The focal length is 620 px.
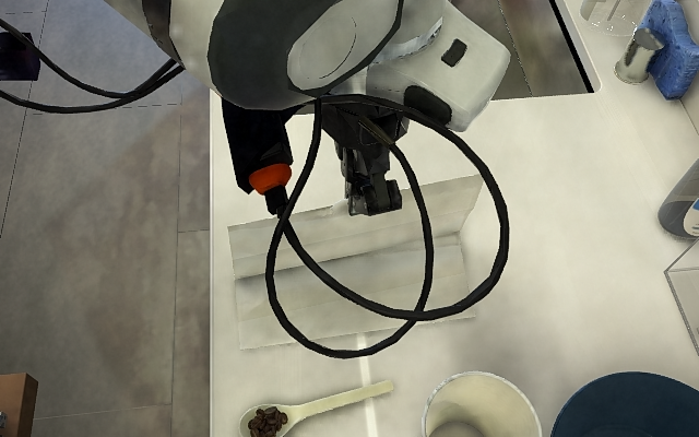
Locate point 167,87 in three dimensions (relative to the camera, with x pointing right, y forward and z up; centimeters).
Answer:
(-56.5, 193.5, 40.5)

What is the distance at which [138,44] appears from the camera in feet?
6.67

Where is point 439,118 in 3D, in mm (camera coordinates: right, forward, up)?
(54, 371, 60)

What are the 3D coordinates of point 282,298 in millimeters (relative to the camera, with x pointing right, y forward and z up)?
(-68, 629, -81)

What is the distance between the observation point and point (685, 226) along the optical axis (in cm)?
65.9

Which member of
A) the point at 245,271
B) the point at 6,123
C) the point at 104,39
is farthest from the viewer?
the point at 104,39

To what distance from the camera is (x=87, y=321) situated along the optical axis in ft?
5.01

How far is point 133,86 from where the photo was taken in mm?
1935

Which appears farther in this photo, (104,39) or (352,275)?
(104,39)

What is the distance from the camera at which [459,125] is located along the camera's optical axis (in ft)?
1.21

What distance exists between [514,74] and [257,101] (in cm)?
84.2

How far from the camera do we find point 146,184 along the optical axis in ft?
5.72

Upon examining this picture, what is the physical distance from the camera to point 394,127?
0.42 meters

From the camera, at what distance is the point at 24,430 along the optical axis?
2.292 ft

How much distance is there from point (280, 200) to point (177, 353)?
1234mm

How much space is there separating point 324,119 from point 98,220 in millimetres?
1409

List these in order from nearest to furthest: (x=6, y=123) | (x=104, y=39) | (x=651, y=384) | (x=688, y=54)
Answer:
1. (x=651, y=384)
2. (x=688, y=54)
3. (x=6, y=123)
4. (x=104, y=39)

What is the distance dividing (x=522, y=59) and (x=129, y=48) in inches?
56.41

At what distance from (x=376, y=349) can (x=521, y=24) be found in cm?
81.1

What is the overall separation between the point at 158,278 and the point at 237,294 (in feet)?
3.41

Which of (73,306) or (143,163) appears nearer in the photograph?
(73,306)

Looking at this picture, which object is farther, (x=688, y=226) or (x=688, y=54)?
(x=688, y=54)

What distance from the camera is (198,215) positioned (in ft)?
5.55
